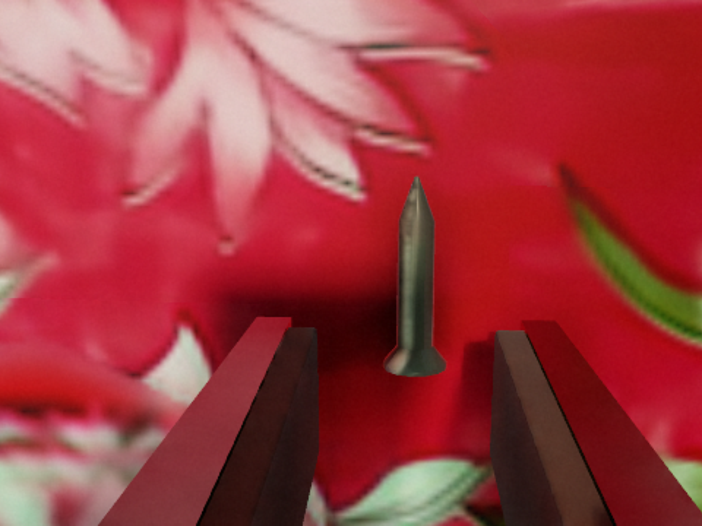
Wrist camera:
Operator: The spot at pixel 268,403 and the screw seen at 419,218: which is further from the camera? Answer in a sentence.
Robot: Of the two, the spot at pixel 268,403 and the screw seen at 419,218, the farther is the screw seen at 419,218.
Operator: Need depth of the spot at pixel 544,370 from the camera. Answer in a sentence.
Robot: The scene depth at the spot at pixel 544,370 is 6.8 cm.
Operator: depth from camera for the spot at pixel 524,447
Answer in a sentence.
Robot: From where the picture was taken, the spot at pixel 524,447 is about 6.1 cm away.
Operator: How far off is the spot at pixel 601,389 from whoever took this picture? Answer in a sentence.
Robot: From where the picture was taken, the spot at pixel 601,389 is about 6.4 cm away.
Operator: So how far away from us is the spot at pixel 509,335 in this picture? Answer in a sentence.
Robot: The camera sees the spot at pixel 509,335 at a depth of 7.9 cm.
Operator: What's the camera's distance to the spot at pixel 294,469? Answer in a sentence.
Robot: The distance between the lens and the spot at pixel 294,469 is 6.6 cm.
